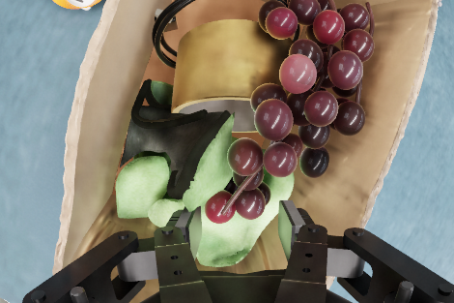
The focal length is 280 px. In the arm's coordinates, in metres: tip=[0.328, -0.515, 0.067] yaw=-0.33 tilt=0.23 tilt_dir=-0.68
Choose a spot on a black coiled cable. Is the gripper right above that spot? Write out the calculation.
Black coiled cable: at (168, 19)
Going straight down, the gripper lands at: (235, 210)
Gap right in the image ≈ -0.035 m
Gap up in the image ≈ 0.114 m
Image right, in the arm's axes = (cos(yaw), sin(yaw)) = (cos(-0.33), sin(-0.33)) = (0.946, -0.324)
Image up, in the arm's axes = (-sin(yaw), cos(yaw)) = (0.324, 0.946)
Move = gap right × image right + gap up × image up = -0.035 × (0.946, -0.324) + 0.114 × (0.324, 0.946) = (0.004, 0.119) m
Goal = tip + move = (0.328, -0.515) + (0.004, 0.119) = (0.332, -0.396) m
Length of the move = √(0.004² + 0.119²) = 0.119 m
Lined up (within 0.02 m)? 0.119 ≥ 0.02, so no
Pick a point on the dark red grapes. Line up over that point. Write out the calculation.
Dark red grapes: at (252, 196)
Going straight down, the gripper lands at: (235, 210)
Gap right in the image ≈ 0.009 m
Gap up in the image ≈ 0.011 m
Image right, in the arm's axes = (cos(yaw), sin(yaw)) = (cos(-0.33), sin(-0.33)) = (0.946, -0.324)
Image up, in the arm's axes = (-sin(yaw), cos(yaw)) = (0.324, 0.946)
Move = gap right × image right + gap up × image up = 0.009 × (0.946, -0.324) + 0.011 × (0.324, 0.946) = (0.012, 0.007) m
Goal = tip + move = (0.328, -0.515) + (0.012, 0.007) = (0.340, -0.508) m
Length of the move = √(0.012² + 0.007²) = 0.014 m
Lined up before the move (within 0.02 m)? 0.014 < 0.02, so yes
